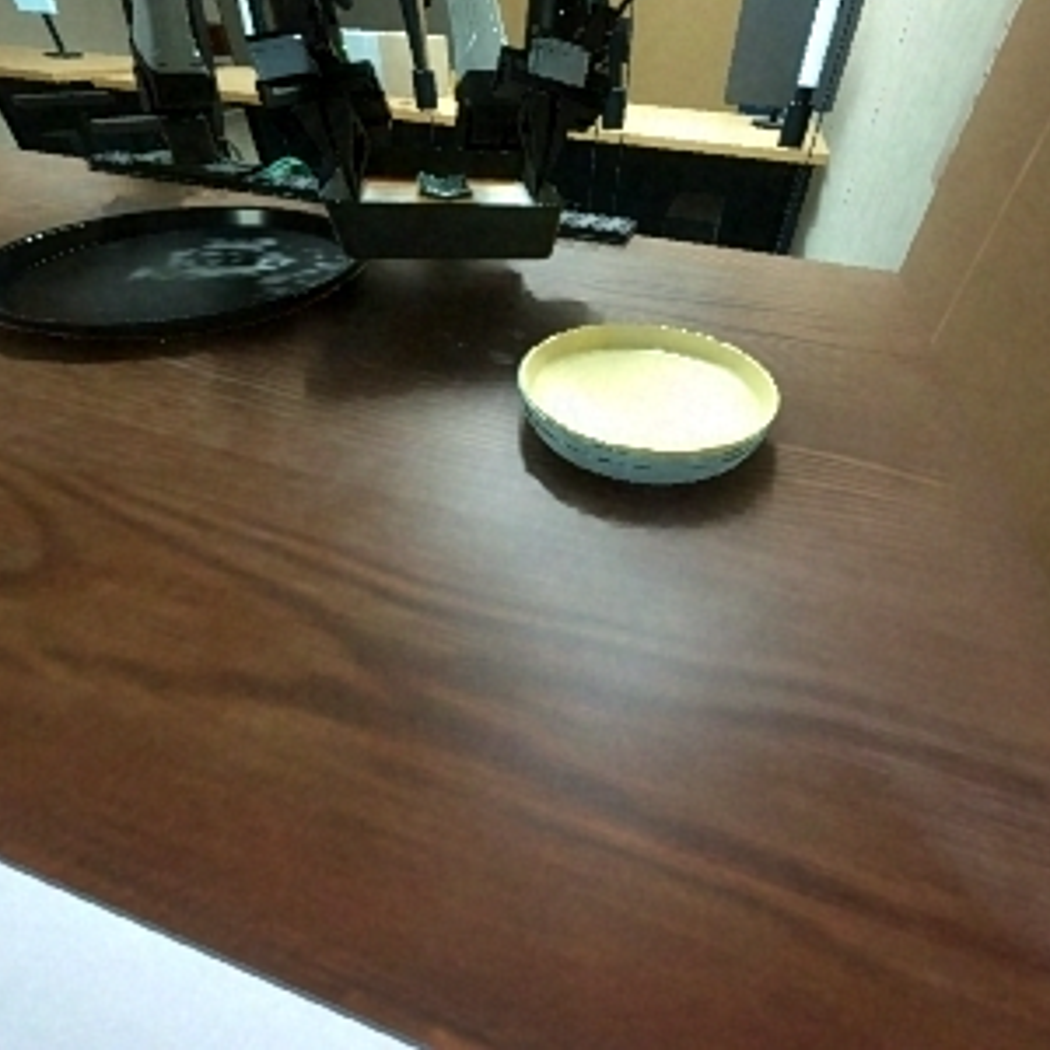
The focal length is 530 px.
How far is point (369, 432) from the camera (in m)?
0.379
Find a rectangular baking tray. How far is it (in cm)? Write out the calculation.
Pixel: (509, 218)
Endpoints: (322, 203), (562, 203)
Apparent span = 562 - 322 = 240 px
Real span: about 17.8 cm
Distance from the camera = focal length * real span / apparent span = 530 * 17.8 / 240 = 39.3 cm
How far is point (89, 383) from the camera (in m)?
0.408
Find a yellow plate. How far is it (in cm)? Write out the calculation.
Pixel: (687, 379)
Endpoints: (525, 392), (777, 392)
Apparent span = 777 - 525 = 252 px
Real span: about 18.4 cm
Distance from the camera = focal length * real span / apparent span = 530 * 18.4 / 252 = 38.7 cm
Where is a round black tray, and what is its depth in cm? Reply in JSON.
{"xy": [264, 278], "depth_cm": 56.7}
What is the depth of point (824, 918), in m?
0.184
